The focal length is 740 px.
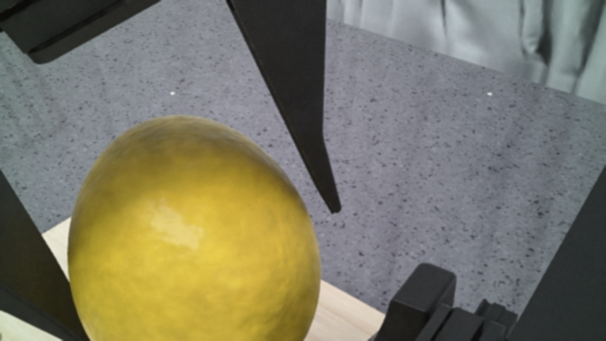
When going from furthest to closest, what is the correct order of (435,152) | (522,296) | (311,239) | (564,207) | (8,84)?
(8,84) > (435,152) > (564,207) > (522,296) > (311,239)

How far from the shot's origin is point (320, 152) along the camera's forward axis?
18.0cm

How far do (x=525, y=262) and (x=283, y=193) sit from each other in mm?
299

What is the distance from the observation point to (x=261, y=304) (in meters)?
0.17

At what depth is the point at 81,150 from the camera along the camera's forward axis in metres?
0.53

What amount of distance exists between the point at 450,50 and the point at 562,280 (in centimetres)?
56.9

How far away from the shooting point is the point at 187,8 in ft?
2.40

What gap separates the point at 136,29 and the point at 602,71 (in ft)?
1.34

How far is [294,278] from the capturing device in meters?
0.17

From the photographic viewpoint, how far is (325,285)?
39.7 cm

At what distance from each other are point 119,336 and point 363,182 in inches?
13.75

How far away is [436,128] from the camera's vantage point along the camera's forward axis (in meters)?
0.57

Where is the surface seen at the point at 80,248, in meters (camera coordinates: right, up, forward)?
(-0.053, -0.019, 0.179)

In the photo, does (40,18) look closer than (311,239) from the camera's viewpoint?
Yes

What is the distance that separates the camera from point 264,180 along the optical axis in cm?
18.4

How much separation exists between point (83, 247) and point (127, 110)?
0.41 m

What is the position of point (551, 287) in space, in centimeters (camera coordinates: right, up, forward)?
(4.3, -2.0, 12.7)

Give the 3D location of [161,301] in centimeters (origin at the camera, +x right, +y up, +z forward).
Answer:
(-3.1, -2.9, 16.3)

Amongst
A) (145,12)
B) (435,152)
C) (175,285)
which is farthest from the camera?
(145,12)

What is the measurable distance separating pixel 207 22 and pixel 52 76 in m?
0.16

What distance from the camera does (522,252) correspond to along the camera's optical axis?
45.4cm

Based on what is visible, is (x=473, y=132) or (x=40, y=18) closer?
(x=40, y=18)

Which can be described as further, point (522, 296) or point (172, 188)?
point (522, 296)
